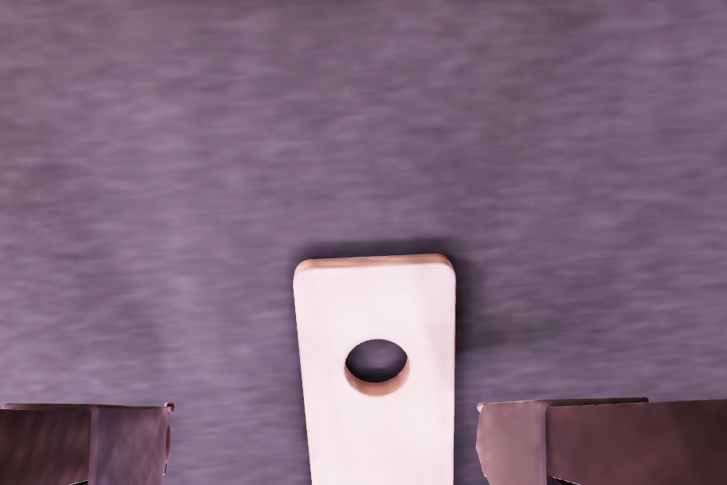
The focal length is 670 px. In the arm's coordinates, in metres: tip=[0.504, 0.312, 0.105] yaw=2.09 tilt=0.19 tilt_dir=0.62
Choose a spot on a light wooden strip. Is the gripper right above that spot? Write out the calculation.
Light wooden strip: pixel (352, 459)
Spot straight below the gripper: (326, 386)
Error right in the image ≈ 0.005 m
Error up in the image ≈ -0.018 m
Image right, in the arm's axes = (cos(yaw), sin(yaw)) = (cos(2.09), sin(2.09)) = (-0.496, 0.868)
Image up, in the arm's axes = (-sin(yaw), cos(yaw)) = (-0.868, -0.496)
Move = error right × image right + error up × image up = 0.005 × (-0.496, 0.868) + (-0.018) × (-0.868, -0.496) = (0.013, 0.013) m
Target = tip + move = (0.504, 0.312) + (0.013, 0.013) = (0.517, 0.325) m
Distance to move = √(0.013² + 0.013²) = 0.018 m
Lined up (within 0.02 m)? 0.018 < 0.02, so yes
